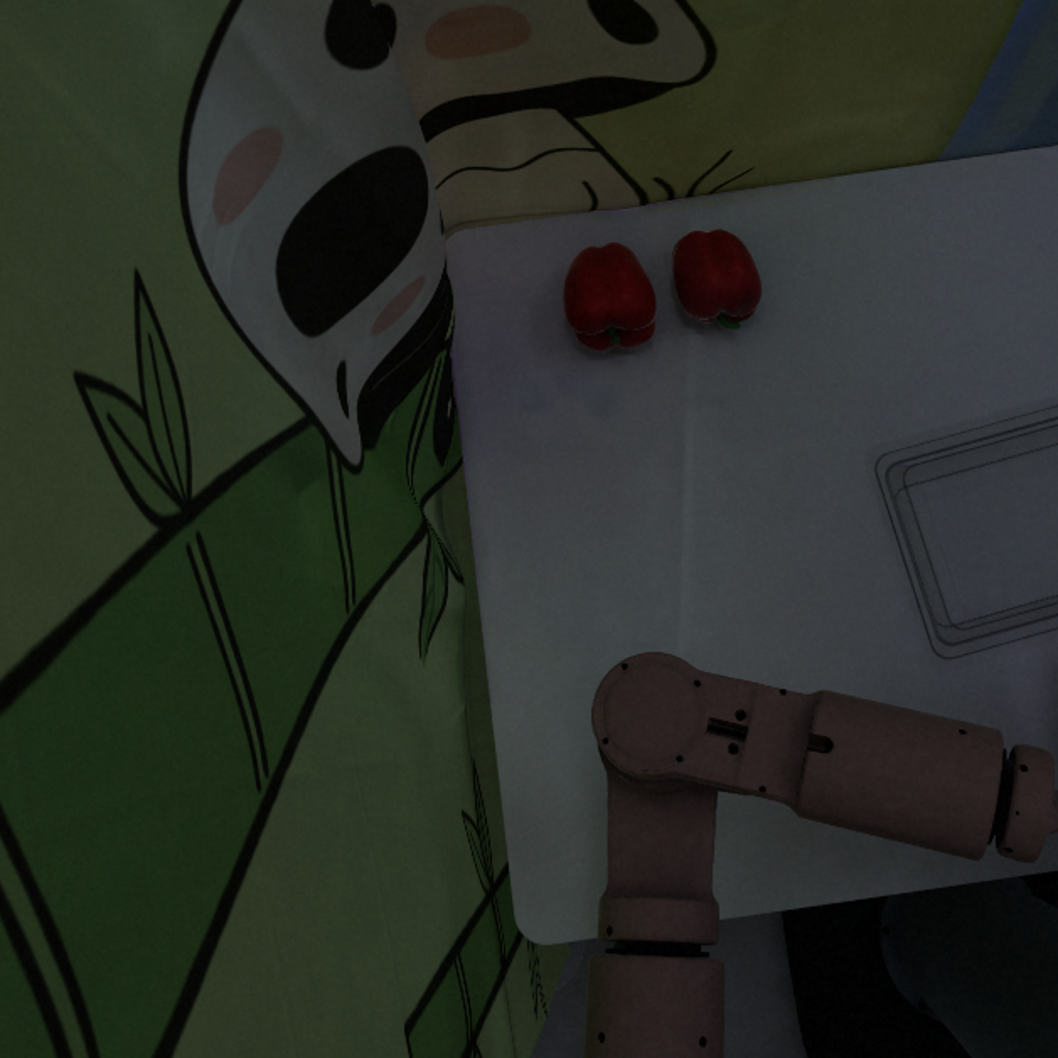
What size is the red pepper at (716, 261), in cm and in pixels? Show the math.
Actual size ≈ 7.5 cm
Opposite edges: (716, 229), (716, 318)
Size in the image = 318 - 229 = 89 px
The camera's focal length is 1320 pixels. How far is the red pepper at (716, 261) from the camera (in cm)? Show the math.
Distance = focal length × actual size / size in the image = 1320 × 7.5 / 89 = 111.2 cm
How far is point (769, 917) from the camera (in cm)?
174.3
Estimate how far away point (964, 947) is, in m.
1.337
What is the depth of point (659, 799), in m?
0.737
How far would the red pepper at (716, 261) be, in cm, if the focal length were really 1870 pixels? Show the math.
Distance = focal length × actual size / size in the image = 1870 × 7.5 / 89 = 157.6 cm
